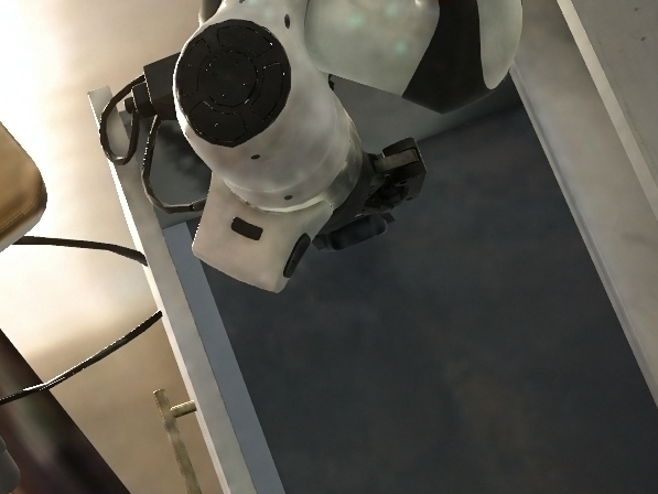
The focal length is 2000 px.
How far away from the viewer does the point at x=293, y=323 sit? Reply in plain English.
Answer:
It's 1.61 meters away.
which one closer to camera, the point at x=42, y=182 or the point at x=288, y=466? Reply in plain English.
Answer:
The point at x=42, y=182, by the look of it.
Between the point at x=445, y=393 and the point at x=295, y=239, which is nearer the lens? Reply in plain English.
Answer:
The closer one is the point at x=295, y=239.
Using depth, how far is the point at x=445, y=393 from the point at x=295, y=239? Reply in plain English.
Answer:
Around 0.38 meters, point to point.
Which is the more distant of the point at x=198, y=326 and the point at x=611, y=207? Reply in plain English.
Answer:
The point at x=198, y=326, it's more distant.
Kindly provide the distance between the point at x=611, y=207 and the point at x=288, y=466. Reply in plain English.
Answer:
I'd say 0.37 meters.
